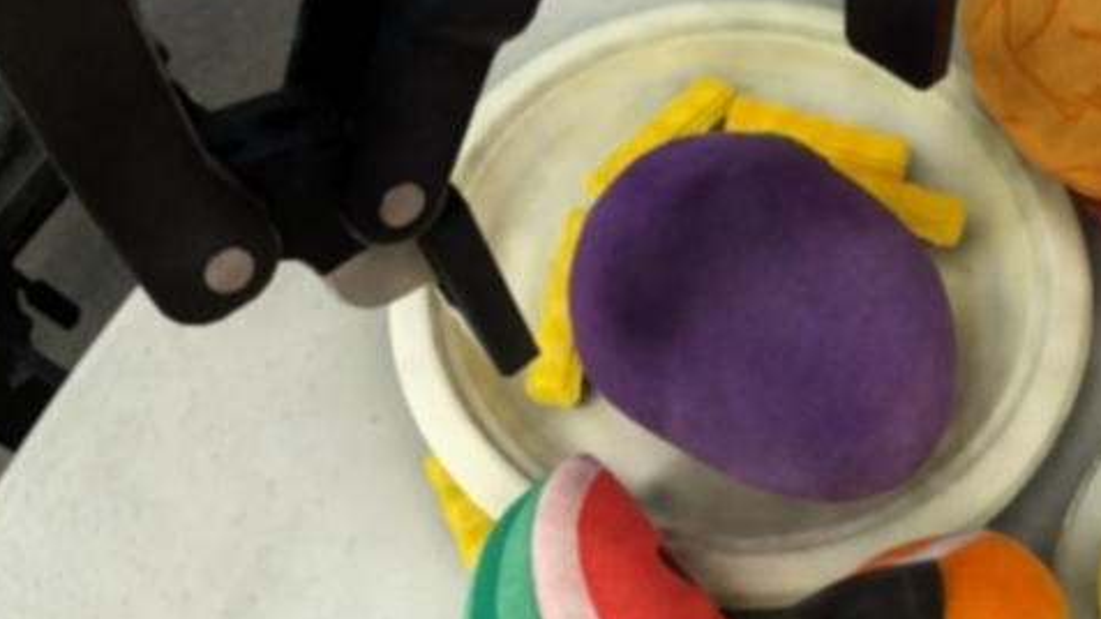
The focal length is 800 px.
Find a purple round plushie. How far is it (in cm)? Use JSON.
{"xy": [762, 326], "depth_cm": 13.5}
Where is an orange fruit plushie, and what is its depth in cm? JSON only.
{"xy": [993, 617], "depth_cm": 11.7}
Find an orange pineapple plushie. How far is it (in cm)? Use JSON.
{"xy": [1090, 58], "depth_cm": 14.4}
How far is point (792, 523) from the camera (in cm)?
17.3
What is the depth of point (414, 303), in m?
0.19
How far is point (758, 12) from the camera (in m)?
0.22
